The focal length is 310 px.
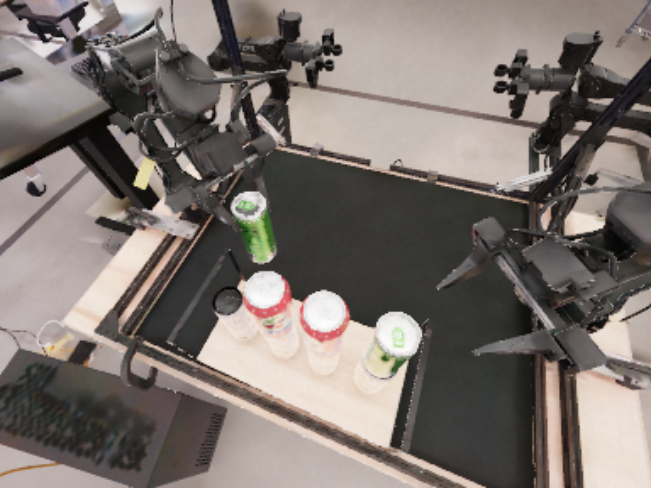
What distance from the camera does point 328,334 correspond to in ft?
1.249

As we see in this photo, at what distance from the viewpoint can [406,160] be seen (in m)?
2.225

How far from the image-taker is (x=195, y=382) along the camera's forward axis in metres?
0.636

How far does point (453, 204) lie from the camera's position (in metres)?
0.909

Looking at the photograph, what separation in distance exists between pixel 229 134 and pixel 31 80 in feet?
4.170

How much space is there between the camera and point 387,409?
580mm

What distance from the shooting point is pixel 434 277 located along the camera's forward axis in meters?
0.781

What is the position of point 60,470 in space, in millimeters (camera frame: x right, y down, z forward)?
(-1117, 948, 1195)

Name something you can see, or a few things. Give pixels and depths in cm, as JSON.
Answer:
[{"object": "red can", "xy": [319, 321], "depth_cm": 38.5}, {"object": "white can", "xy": [368, 377], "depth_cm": 47.8}, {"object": "green can", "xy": [255, 231], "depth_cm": 45.8}]

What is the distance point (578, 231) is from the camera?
86.7cm

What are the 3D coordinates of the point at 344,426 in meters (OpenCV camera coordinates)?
(0.032, 0.330, 0.562)

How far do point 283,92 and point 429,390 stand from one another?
105.4 centimetres

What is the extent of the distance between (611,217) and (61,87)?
1.499 meters

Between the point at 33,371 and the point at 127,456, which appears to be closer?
the point at 127,456

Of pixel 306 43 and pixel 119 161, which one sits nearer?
pixel 306 43

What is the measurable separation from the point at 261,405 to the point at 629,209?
1.994 feet

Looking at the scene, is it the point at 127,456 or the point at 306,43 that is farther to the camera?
the point at 306,43

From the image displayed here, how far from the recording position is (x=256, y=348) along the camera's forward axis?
632mm
